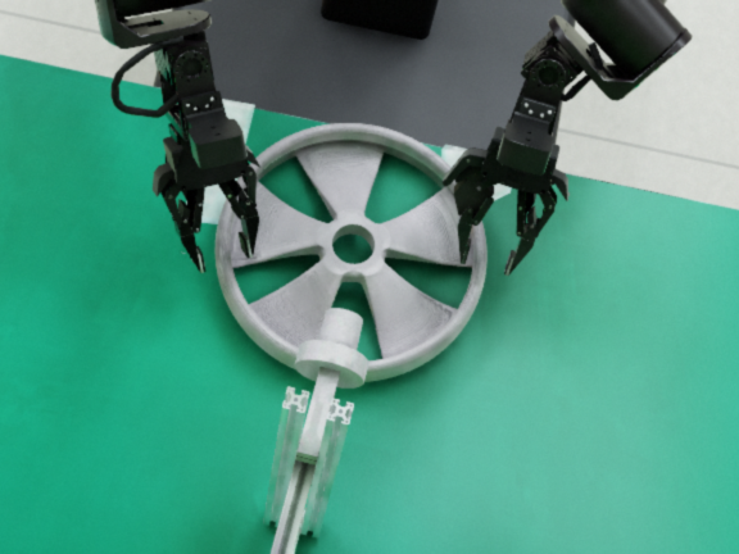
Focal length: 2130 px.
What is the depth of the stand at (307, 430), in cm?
187.6
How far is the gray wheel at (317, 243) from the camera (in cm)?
228.7
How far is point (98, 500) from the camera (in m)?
2.192
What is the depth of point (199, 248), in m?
2.220
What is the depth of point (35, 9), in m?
3.287
